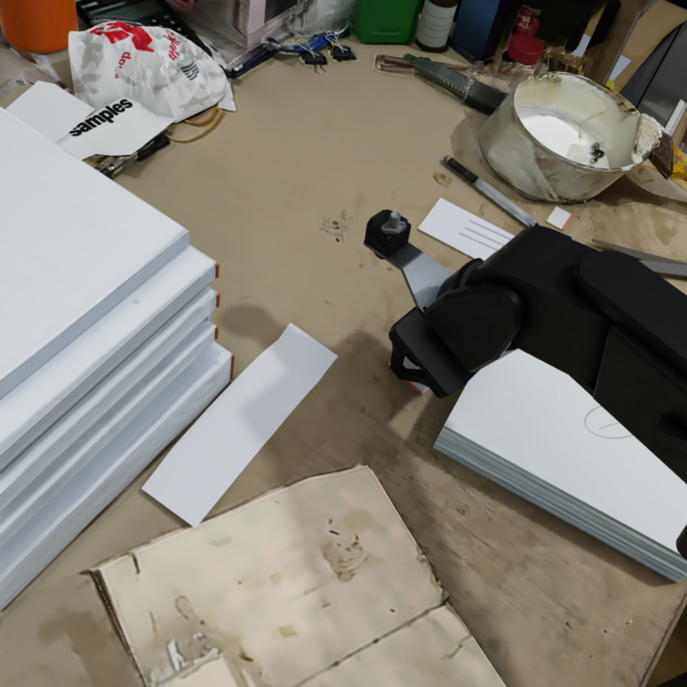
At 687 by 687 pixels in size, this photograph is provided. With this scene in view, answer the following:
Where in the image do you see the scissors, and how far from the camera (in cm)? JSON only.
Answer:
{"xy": [656, 264], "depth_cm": 80.3}

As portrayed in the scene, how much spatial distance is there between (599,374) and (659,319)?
0.053 m

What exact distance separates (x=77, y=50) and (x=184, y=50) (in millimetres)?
107

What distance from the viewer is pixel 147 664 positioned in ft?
1.712

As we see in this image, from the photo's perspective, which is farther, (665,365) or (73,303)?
(73,303)

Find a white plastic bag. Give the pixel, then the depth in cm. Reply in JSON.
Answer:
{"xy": [140, 65], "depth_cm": 80.3}

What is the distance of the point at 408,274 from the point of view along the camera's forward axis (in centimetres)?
59.6

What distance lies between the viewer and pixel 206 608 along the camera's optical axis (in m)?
0.548

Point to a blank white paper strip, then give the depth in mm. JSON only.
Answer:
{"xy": [204, 468], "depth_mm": 605}

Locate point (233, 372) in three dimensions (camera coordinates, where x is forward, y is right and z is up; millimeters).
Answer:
(650, -90, -23)

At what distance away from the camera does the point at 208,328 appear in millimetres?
578

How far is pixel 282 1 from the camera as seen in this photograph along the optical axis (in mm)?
930

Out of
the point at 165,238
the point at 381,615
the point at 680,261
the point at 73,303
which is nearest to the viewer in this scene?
the point at 73,303

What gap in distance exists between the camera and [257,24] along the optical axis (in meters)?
0.908

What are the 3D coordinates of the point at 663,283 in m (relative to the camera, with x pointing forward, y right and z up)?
(0.468, 0.188, 0.035)

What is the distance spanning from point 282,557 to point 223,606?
5.4 centimetres

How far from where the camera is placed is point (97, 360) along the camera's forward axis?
1.577 ft

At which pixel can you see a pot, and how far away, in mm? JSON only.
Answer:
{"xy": [583, 124], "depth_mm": 918}

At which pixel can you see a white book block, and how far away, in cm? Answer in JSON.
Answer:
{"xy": [31, 424], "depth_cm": 45.1}

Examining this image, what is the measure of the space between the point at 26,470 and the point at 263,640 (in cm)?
19.8

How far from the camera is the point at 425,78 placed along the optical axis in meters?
0.936

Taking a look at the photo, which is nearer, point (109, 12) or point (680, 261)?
point (680, 261)
